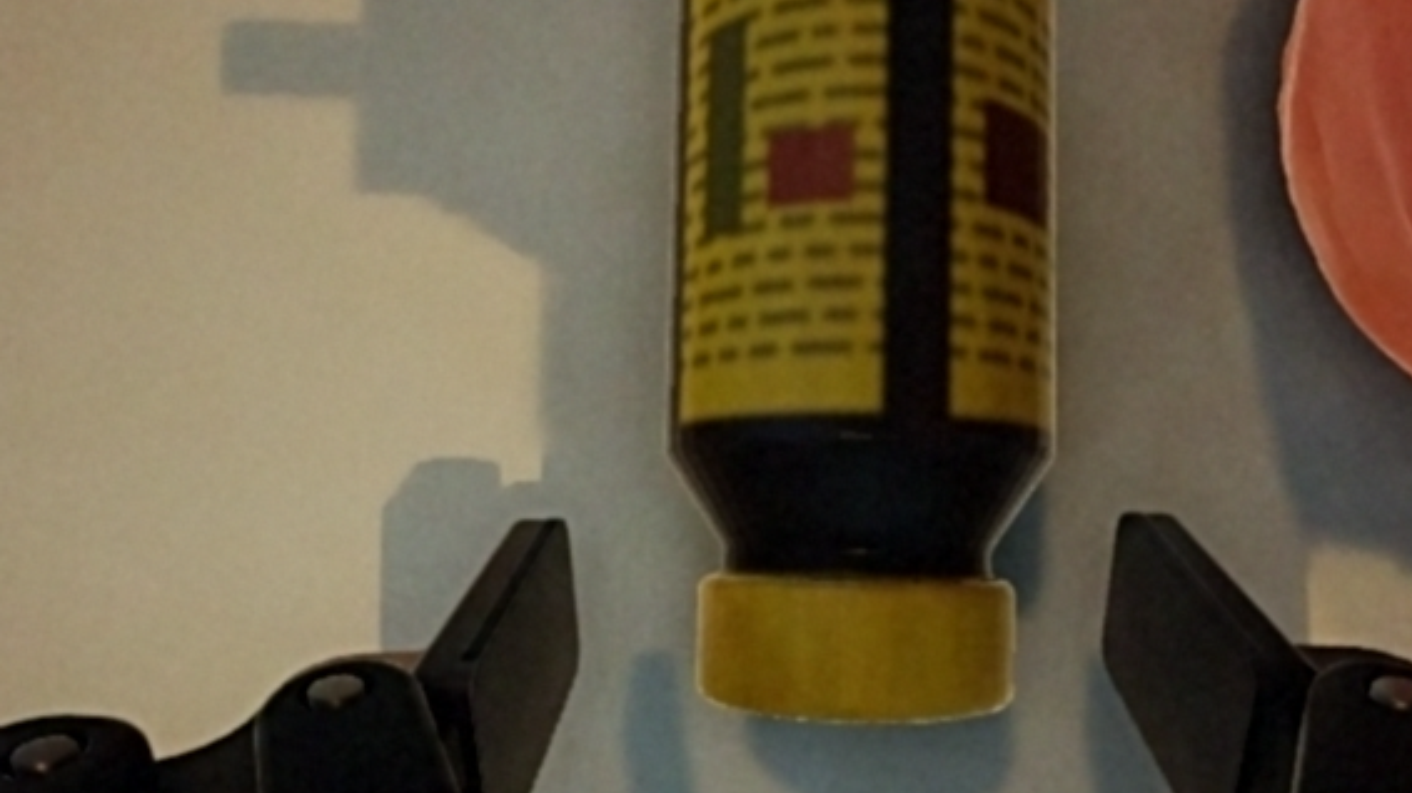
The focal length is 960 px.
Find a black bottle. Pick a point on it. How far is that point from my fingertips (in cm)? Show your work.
Where the fingertips would meet: pixel (839, 559), depth ≈ 12.6 cm
Black bottle: pixel (836, 143), depth ≈ 10.7 cm
Forward = object depth − fingertip depth = 10.7 − 12.6 = -1.9 cm
Right of the fingertips ≈ -0.1 cm
Down from the fingertips ≈ -4.8 cm
Distance = √(forward² + right² + down²) = √((-1.9)² + (-0.1)² + (-4.8)²) = 5.2 cm
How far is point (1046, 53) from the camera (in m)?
0.120
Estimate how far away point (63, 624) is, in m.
0.155
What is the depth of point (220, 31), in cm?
16.2
